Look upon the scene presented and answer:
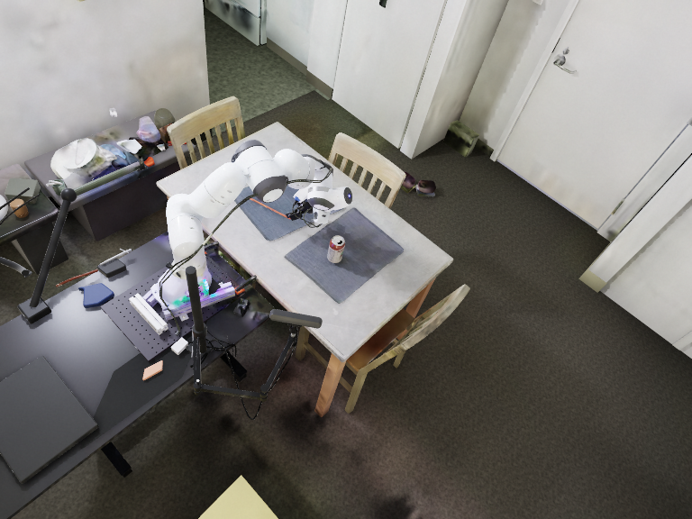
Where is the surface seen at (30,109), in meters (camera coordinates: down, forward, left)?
(-0.756, 2.531, 1.592)

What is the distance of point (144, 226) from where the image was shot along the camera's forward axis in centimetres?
306.5

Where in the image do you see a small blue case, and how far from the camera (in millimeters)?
(96,299), 1899 millimeters

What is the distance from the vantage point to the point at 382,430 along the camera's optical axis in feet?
8.336

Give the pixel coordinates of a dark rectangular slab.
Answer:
[39, 402]

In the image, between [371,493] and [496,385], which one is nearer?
[371,493]

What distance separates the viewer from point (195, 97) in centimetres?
326.5

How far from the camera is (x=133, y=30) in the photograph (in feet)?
8.724

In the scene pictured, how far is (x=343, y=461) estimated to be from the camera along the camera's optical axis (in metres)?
2.418

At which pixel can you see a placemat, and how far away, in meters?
(349, 274), 2.154 meters

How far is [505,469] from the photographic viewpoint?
2.519 m

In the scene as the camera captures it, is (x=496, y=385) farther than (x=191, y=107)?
No

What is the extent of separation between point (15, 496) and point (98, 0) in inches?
85.95

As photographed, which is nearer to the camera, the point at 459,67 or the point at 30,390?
the point at 30,390

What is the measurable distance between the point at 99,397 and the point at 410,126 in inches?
108.98

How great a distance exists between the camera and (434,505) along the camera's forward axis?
2363 mm

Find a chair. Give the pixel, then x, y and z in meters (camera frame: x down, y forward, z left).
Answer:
[372, 346], at (0.399, 2.306, -0.122)

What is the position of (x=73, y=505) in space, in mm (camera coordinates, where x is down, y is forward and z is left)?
(1045, 2137, 1160)

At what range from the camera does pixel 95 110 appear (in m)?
2.802

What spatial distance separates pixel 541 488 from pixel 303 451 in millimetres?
1199

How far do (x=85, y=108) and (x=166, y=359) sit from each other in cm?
169.2
